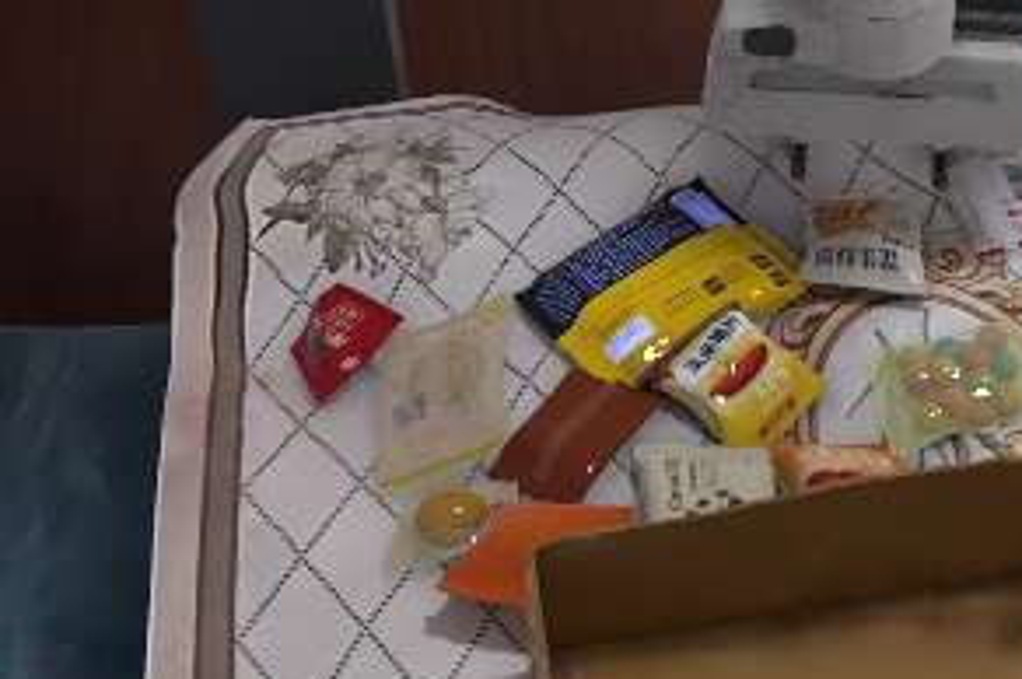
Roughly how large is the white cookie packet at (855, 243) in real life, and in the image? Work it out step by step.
Physical span ≈ 6.9 cm
Edge pixels: (809, 243), (920, 243)
Apparent span = 920 − 809 = 111 px
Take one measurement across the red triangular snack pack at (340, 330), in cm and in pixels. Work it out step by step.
Physical span ≈ 6.2 cm
Edge pixels: (301, 370), (374, 297)
Apparent span = √((374 − 301)² + (370 − 297)²) = 103 px
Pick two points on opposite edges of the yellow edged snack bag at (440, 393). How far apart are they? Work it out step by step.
Physical span ≈ 7.1 cm
Edge pixels: (382, 393), (503, 393)
Apparent span = 503 − 382 = 121 px
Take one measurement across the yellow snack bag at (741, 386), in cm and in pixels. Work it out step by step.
Physical span ≈ 8.3 cm
Edge pixels: (683, 335), (787, 427)
Apparent span = √((787 − 683)² + (427 − 335)²) = 139 px
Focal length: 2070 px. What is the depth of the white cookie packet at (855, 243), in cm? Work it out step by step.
Distance = focal length × physical span / apparent span = 2070 × 6.9 / 111 = 128.7 cm
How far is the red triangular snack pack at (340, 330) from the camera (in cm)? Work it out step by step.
Distance = focal length × physical span / apparent span = 2070 × 6.2 / 103 = 124.6 cm
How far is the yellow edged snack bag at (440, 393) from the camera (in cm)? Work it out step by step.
Distance = focal length × physical span / apparent span = 2070 × 7.1 / 121 = 121.5 cm
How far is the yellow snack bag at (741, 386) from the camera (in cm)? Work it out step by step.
Distance = focal length × physical span / apparent span = 2070 × 8.3 / 139 = 123.6 cm
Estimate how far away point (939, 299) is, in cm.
129.0
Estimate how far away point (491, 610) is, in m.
1.125
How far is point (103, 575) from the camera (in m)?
1.499
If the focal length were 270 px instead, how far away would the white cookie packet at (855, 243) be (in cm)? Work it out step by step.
Distance = focal length × physical span / apparent span = 270 × 6.9 / 111 = 16.8 cm
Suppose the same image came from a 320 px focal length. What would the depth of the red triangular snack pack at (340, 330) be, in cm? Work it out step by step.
Distance = focal length × physical span / apparent span = 320 × 6.2 / 103 = 19.3 cm
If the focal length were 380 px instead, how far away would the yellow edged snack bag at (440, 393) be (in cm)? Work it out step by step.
Distance = focal length × physical span / apparent span = 380 × 7.1 / 121 = 22.3 cm
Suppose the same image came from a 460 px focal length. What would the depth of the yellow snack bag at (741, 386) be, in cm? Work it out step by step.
Distance = focal length × physical span / apparent span = 460 × 8.3 / 139 = 27.5 cm
